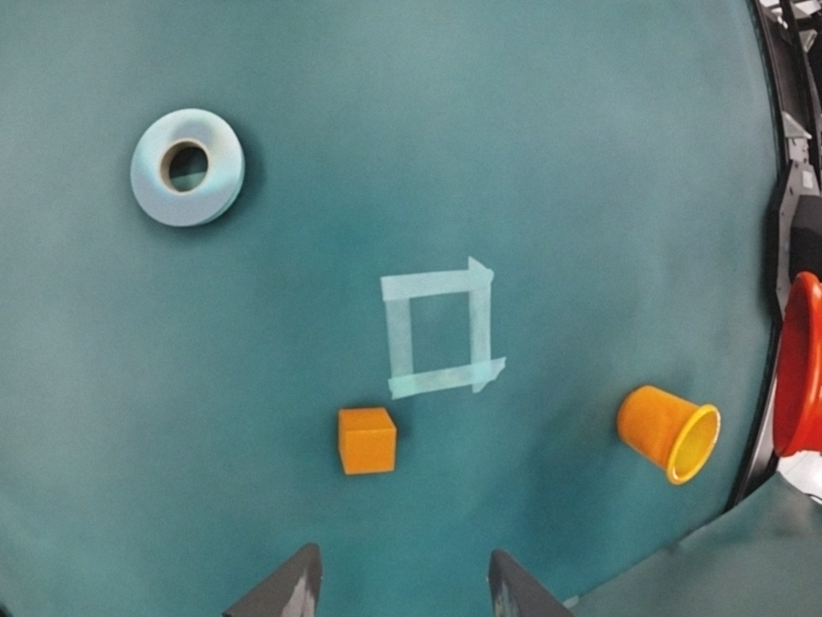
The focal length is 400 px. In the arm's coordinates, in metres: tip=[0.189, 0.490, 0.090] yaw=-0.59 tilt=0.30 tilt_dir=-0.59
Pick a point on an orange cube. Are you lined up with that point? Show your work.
Orange cube: at (370, 432)
Where the gripper would land: (340, 401)
Error right in the picture: about 0.010 m
Error up in the picture: about -0.006 m
Picture right, in the arm's axes = (cos(yaw), sin(yaw)) = (cos(-0.59), sin(-0.59)) = (0.831, -0.556)
Picture up, in the arm's axes = (-sin(yaw), cos(yaw)) = (0.556, 0.831)
Move = error right * picture right + error up * picture up = 0.010 * (0.831, -0.556) + (-0.006) * (0.556, 0.831) = (0.005, -0.011) m
Goal = tip + move = (0.189, 0.490) + (0.005, -0.011) = (0.194, 0.479) m
Length of the move = sqrt(0.005^2 + (-0.011)^2) = 0.012 m
Lined up (within 0.02 m)? 0.012 < 0.02, so yes
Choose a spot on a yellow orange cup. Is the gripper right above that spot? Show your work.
Yellow orange cup: at (661, 440)
Where the gripper would land: (340, 401)
Error right in the picture: about 0.198 m
Error up in the picture: about -0.042 m
Picture right, in the arm's axes = (cos(yaw), sin(yaw)) = (cos(-0.59), sin(-0.59)) = (0.831, -0.556)
Picture up, in the arm's axes = (-sin(yaw), cos(yaw)) = (0.556, 0.831)
Move = error right * picture right + error up * picture up = 0.198 * (0.831, -0.556) + (-0.042) * (0.556, 0.831) = (0.141, -0.145) m
Goal = tip + move = (0.189, 0.490) + (0.141, -0.145) = (0.330, 0.345) m
Length of the move = sqrt(0.141^2 + (-0.145)^2) = 0.202 m
Lined up (within 0.02 m)? 0.202 >= 0.02, so no
